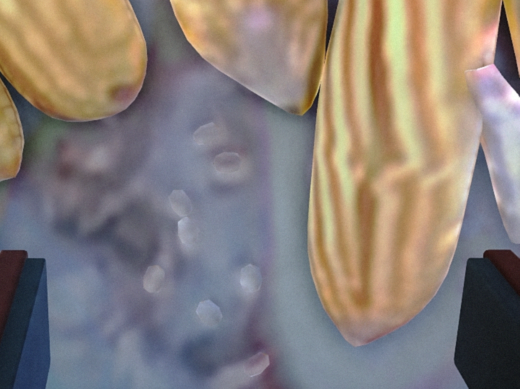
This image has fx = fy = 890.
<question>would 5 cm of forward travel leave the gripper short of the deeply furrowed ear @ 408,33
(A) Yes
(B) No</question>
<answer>A</answer>
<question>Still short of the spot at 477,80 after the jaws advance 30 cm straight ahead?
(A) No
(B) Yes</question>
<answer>A</answer>
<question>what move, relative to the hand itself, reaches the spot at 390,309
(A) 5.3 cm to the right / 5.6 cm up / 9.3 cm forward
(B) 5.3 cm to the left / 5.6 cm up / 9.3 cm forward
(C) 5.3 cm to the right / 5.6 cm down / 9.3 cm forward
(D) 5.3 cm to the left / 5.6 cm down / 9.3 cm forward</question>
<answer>C</answer>
